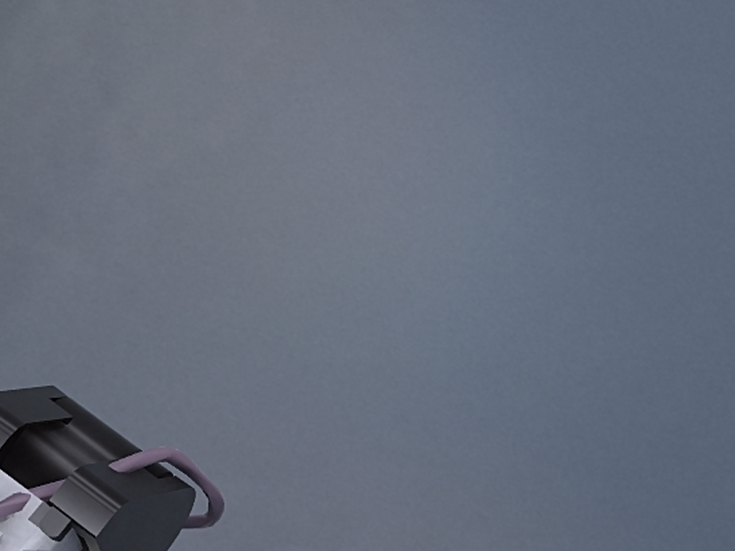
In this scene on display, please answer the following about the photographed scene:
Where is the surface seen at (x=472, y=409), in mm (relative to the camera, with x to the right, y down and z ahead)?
(70, 90, 2019)

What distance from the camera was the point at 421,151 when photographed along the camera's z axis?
2.14 m

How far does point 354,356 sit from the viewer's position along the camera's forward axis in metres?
2.03

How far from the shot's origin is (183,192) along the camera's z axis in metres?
2.09

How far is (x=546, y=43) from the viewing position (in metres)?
2.23

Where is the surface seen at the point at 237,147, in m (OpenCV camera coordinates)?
(-0.093, -0.091, 2.118)

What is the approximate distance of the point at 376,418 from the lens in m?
2.00

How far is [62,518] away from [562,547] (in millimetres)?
631

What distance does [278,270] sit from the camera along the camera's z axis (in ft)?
6.76

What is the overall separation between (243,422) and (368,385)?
0.305 ft

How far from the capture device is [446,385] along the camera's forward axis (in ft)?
6.65

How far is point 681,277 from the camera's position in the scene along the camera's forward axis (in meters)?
2.12

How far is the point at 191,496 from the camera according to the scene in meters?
1.50

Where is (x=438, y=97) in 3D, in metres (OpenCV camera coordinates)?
(0.052, -0.130, 2.176)
